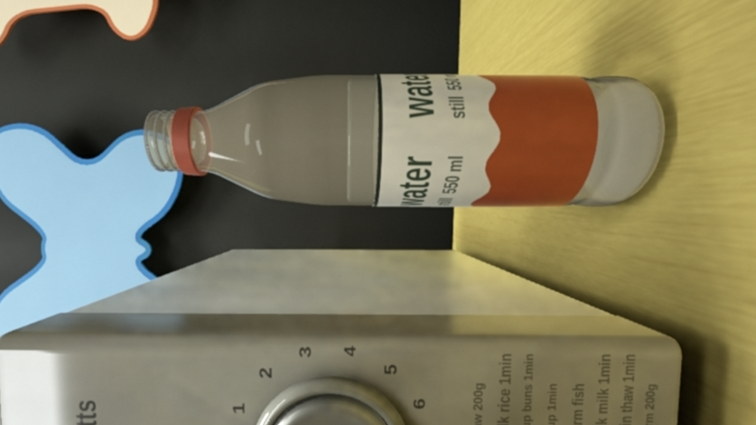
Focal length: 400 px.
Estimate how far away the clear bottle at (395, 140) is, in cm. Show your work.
True size: about 21.3 cm
Endpoints: (143, 140), (663, 140)
Size in pixels = 663 - 143 = 520 px
Distance = focal length * true size / size in pixels = 400 * 21.3 / 520 = 16.4 cm
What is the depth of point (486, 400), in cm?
13.6
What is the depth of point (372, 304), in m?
0.18
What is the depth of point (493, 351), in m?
0.14
